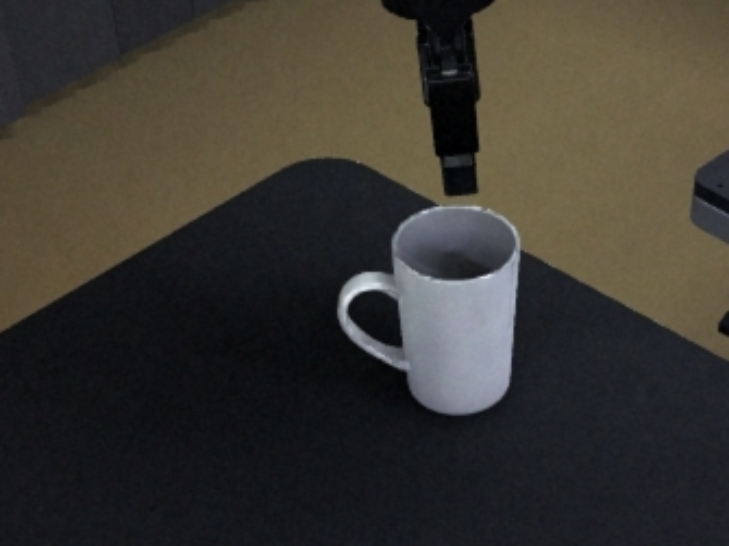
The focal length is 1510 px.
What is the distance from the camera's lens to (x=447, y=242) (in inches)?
40.85

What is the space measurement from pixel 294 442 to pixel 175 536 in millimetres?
107

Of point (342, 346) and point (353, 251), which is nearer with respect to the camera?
point (342, 346)

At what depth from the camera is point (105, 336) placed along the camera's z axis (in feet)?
3.706

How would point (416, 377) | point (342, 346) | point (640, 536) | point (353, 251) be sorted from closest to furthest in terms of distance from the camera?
point (640, 536) → point (416, 377) → point (342, 346) → point (353, 251)

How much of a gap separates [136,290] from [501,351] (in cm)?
31.0

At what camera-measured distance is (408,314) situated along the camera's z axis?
1.000 metres

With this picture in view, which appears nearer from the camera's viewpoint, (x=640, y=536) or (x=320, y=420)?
(x=640, y=536)

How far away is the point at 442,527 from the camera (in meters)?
0.964

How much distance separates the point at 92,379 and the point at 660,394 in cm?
40.3

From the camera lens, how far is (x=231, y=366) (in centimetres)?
109.5

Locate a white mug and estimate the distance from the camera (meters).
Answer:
[477,283], 0.961 meters

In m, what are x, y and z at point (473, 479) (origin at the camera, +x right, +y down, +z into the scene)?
(0.072, 0.136, 0.995)

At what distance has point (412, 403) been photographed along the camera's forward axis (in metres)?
1.054

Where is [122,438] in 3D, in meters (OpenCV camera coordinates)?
(-0.165, 0.113, 1.045)

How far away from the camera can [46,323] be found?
3.757ft

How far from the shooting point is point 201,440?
1039 millimetres

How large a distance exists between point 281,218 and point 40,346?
22.4 centimetres
